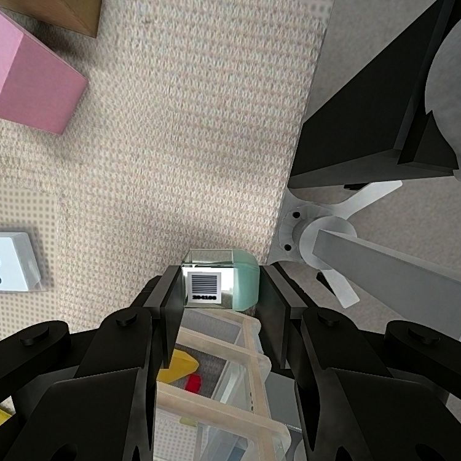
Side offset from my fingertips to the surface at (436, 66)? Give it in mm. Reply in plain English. The horizontal offset in the image from the tool tip to the surface at (436, 66) is 202 mm to the right.
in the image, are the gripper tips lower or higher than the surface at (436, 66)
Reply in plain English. The gripper tips are lower in the image.
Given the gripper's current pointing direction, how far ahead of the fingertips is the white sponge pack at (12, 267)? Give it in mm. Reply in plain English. To be level with the white sponge pack, the gripper must still advance 151 mm.
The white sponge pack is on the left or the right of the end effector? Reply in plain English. With the gripper as reference, the white sponge pack sits to the left.
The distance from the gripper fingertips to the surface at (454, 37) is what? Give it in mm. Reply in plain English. The Euclidean distance from the gripper fingertips to the surface at (454, 37) is 300 mm.
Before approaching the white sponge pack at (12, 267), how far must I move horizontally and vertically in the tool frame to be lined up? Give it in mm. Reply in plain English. In the gripper frame, pointing the fingers straight at the white sponge pack at (12, 267) calls for a shift of 258 mm to the left and 49 mm down.
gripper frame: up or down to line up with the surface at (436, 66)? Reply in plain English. In gripper coordinates, the vertical direction toward the surface at (436, 66) is up.
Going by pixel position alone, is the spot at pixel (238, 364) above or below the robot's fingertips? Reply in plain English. In the image, the spot at pixel (238, 364) is below the robot's fingertips.
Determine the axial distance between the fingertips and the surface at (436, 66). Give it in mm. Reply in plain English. Counting only the direction the gripper points, the surface at (436, 66) is ahead of the jaw tips by 127 mm.
